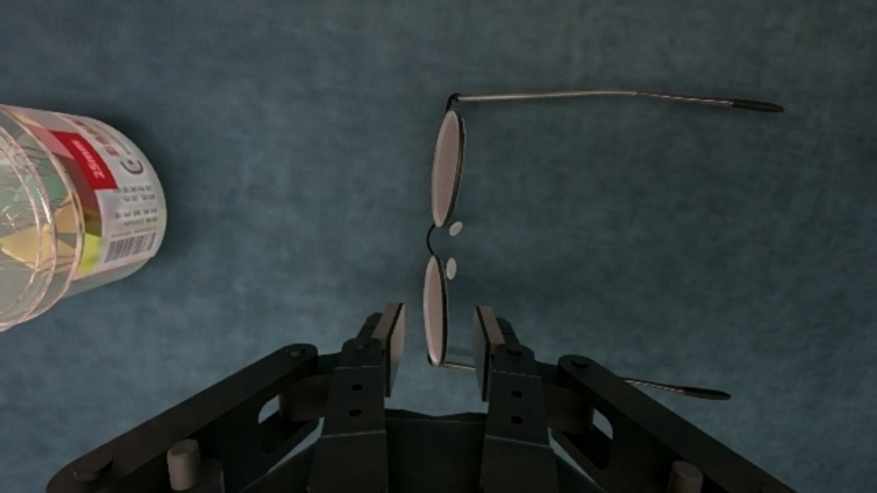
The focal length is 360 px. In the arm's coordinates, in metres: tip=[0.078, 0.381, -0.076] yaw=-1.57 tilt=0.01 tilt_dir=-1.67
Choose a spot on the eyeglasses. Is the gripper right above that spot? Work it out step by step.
Eyeglasses: pixel (450, 170)
Spot straight below the gripper: (438, 321)
Gap right in the picture ≈ 0.002 m
Gap up in the picture ≈ 0.066 m
Picture right, in the arm's axes = (cos(yaw), sin(yaw)) = (cos(-1.57), sin(-1.57)) = (0.001, -1.000)
Picture up, in the arm's axes = (-sin(yaw), cos(yaw)) = (1.000, 0.001)
Move = gap right × picture right + gap up × picture up = 0.002 × (0.001, -1.000) + 0.066 × (1.000, 0.001) = (0.066, -0.002) m
Goal = tip + move = (0.078, 0.381) + (0.066, -0.002) = (0.144, 0.379) m
Length of the move = √(0.066² + (-0.002)²) = 0.066 m
Lined up (within 0.02 m)? 0.066 ≥ 0.02, so no
